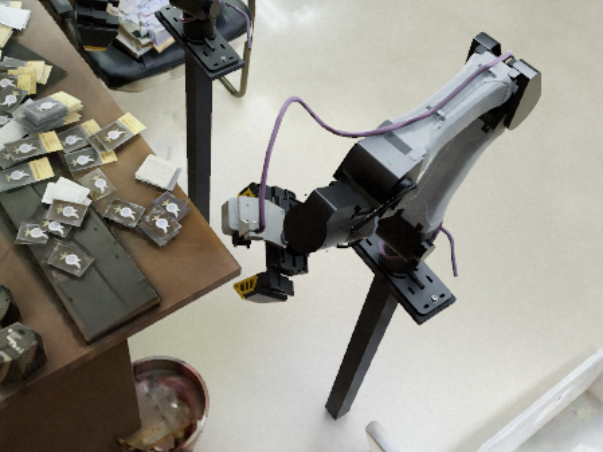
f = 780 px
Q: Tell me the distance from the viewpoint to the waste bin at 163,380. I need it in m. Roughly is fine. Answer in a sentence.
A: The waste bin at 163,380 has a depth from the camera of 1.6 m.
Q: Of the two, the dark grey flat panel at 110,286 and pixel 239,238, which is closest to the camera? Answer in a sentence.
A: Checking the dark grey flat panel at 110,286 against pixel 239,238, the one with less depth is pixel 239,238.
Q: Tell me: pixel 47,30 or pixel 81,243, which is nearer the camera? Answer in a sentence.
A: Comparing pixel 47,30 with pixel 81,243, the nearer to the camera is pixel 81,243.
Q: I need to know if the pin card at 16,152 is closer than 1 m to the camera.
A: No
